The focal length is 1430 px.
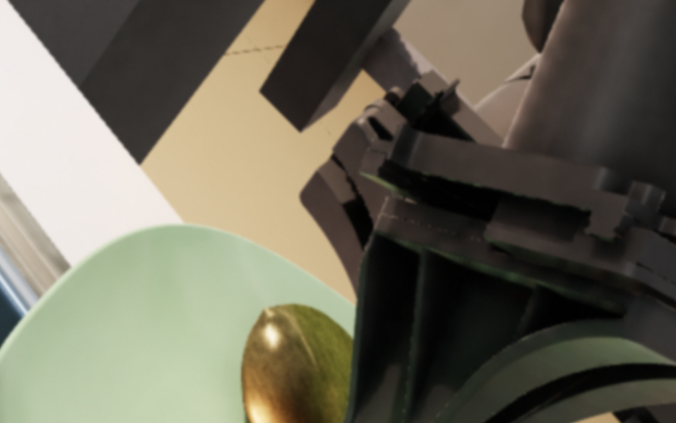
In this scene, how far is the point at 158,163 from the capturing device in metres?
2.235

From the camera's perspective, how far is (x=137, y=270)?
1.451ft

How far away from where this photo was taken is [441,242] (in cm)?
37.1

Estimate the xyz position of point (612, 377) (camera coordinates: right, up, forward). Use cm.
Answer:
(6.7, -4.1, 35.7)

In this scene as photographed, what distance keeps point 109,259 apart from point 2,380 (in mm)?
73

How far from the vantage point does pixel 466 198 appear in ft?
1.287

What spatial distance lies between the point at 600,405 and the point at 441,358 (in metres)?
0.043

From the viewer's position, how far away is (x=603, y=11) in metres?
0.358

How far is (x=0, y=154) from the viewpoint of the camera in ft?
1.914

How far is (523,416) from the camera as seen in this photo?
371 mm

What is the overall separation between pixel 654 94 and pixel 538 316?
0.060 metres

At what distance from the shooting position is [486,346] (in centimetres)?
37.1

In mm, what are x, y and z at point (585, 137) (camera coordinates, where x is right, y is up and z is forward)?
(59, 18, 350)

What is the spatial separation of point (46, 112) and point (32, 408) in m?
0.270

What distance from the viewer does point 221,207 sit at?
7.403ft

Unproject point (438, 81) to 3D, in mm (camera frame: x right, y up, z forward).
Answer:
(35, 46, 512)

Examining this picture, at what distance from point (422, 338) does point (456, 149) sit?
0.171 ft
